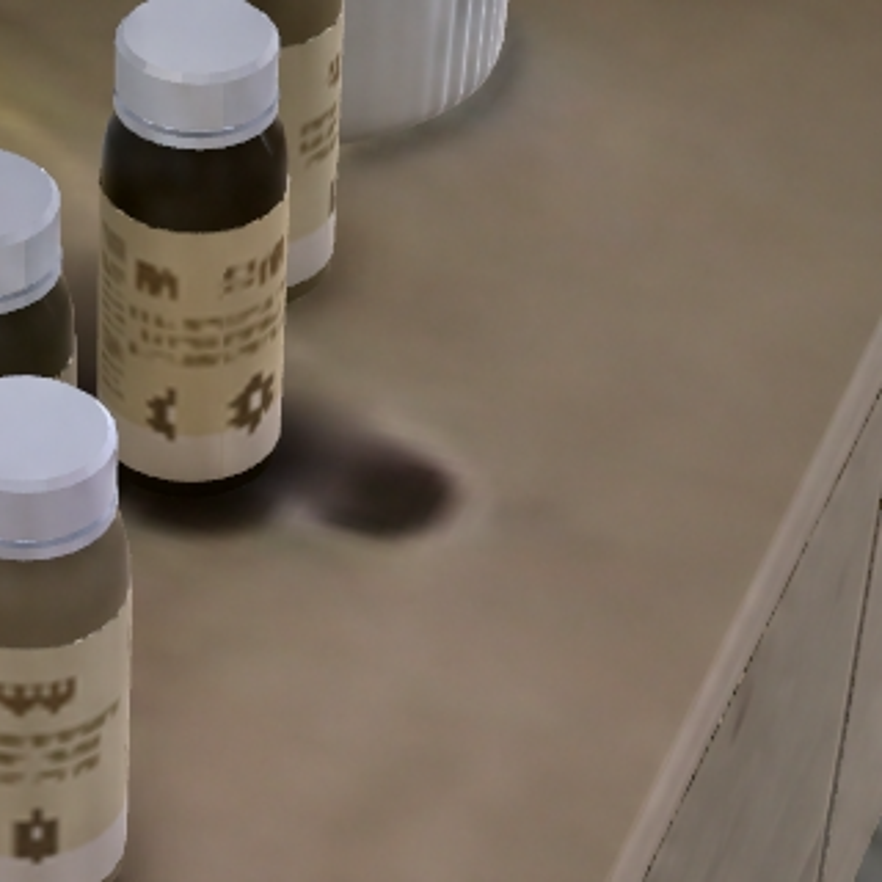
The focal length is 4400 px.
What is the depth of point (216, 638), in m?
0.889
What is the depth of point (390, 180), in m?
1.017
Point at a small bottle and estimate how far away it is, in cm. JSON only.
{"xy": [230, 202], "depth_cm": 87.6}
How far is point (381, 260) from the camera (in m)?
0.993
